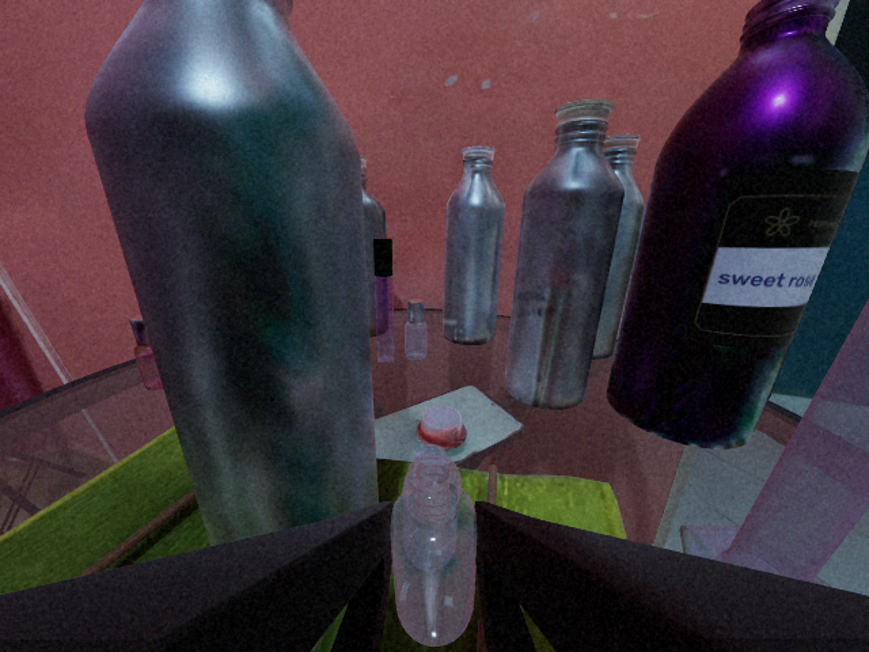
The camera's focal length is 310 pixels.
| the large purple bottle at [693, 370] depth from viewpoint | 19.4 centimeters |
| required lateral move for the large purple bottle at [693, 370] | right |
| in-hand camera vertical offset from the gripper's centerline to the large purple bottle at [693, 370] | up: 3.2 centimeters |
